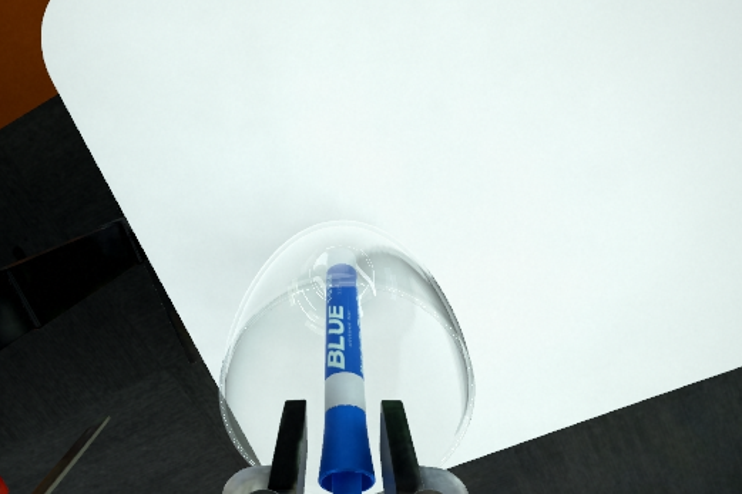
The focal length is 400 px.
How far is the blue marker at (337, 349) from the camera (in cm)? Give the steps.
Actual size: about 1.5 cm
Edges: (324, 349), (361, 349)
Size in pixels = 361 - 324 = 37 px
Distance from the camera = focal length * actual size / size in pixels = 400 * 1.5 / 37 = 16.2 cm
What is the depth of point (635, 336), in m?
0.25
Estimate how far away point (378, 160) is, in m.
0.22
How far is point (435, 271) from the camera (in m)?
0.24
